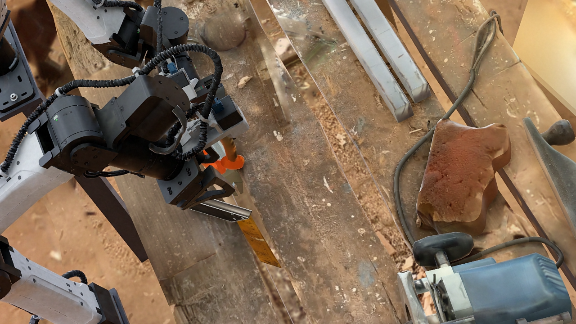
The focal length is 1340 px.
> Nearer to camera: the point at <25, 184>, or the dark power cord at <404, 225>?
point at <25, 184>
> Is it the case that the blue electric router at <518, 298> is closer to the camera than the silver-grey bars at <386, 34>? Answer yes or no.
Yes.
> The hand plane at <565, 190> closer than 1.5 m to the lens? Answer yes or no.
No.
